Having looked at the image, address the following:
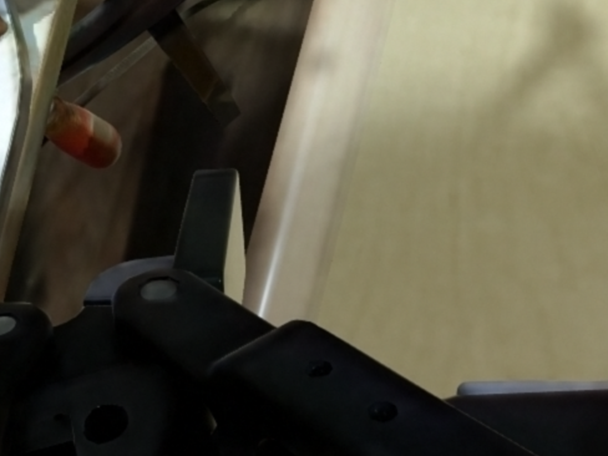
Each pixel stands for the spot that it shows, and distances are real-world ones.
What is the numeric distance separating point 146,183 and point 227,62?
18.0 cm

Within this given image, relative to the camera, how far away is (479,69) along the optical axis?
0.307m

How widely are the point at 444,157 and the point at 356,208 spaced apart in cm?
3.5

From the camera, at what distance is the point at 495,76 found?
307 mm

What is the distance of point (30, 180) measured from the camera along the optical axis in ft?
1.123

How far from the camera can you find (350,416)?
0.084 m

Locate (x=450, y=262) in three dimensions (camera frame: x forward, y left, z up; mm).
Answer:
(300, -49, -11)

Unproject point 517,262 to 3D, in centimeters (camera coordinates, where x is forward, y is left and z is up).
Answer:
(29.9, -7.2, -1.1)

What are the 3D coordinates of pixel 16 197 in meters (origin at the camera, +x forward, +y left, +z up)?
(0.332, 0.106, 0.012)

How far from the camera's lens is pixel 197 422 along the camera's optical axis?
0.117 meters

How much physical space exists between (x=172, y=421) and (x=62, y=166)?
3.340 ft

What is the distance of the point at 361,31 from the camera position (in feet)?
1.017

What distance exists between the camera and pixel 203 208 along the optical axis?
0.453 feet

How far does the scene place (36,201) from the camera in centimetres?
108.6

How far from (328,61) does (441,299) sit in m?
0.091

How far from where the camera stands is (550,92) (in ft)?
1.002
